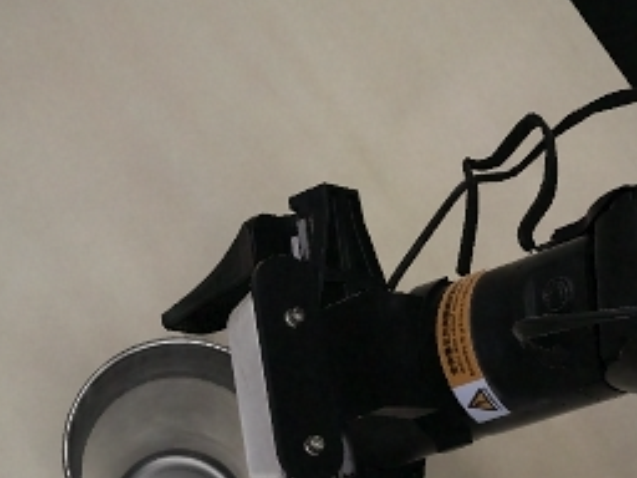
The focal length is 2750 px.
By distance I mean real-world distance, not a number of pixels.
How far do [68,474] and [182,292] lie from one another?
172 millimetres

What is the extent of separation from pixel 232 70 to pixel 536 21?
13.9 centimetres

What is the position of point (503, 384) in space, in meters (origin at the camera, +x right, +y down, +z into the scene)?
(0.064, 0.050, 0.948)

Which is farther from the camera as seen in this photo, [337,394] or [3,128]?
[3,128]

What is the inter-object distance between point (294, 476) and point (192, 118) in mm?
319

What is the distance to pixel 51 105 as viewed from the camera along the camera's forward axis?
3.969 ft

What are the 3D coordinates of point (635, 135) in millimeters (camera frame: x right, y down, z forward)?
(141, -46, 1220)

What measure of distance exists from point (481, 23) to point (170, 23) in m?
0.139

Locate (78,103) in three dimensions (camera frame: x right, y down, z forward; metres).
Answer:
(-0.105, -0.059, 1.211)

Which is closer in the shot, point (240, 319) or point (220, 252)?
point (240, 319)

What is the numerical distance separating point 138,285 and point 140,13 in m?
0.126

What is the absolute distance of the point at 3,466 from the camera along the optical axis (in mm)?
1158

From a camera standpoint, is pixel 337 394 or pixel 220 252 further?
pixel 220 252

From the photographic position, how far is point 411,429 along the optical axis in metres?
0.979

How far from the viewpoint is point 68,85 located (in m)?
1.213

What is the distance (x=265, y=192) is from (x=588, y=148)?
0.145m

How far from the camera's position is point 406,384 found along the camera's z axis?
3.132 ft

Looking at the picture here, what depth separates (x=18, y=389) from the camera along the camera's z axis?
1.169 metres

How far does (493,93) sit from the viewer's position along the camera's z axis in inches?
48.13

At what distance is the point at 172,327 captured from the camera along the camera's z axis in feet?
3.531

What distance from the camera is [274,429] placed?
0.928m
